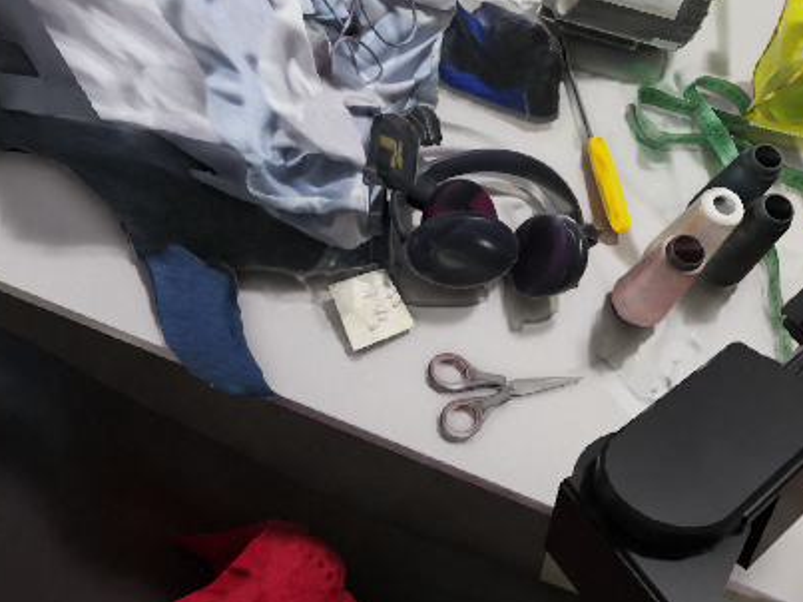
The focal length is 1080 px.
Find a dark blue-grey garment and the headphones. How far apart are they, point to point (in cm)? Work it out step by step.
Dark blue-grey garment: pixel (140, 176), depth ≈ 97.8 cm
Headphones: pixel (471, 238), depth ≈ 94.6 cm
Difference across the image ≈ 30.2 cm
Depth difference = 97.8 − 94.6 = 3.2 cm
Straight-line distance = √(difference across the image² + depth difference²) = √(30.2² + 3.2²) = 30.4 cm
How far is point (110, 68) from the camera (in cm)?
90.0
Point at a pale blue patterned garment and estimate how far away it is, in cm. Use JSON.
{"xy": [196, 64], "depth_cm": 90.7}
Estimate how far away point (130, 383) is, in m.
1.301
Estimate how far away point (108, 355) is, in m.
1.313
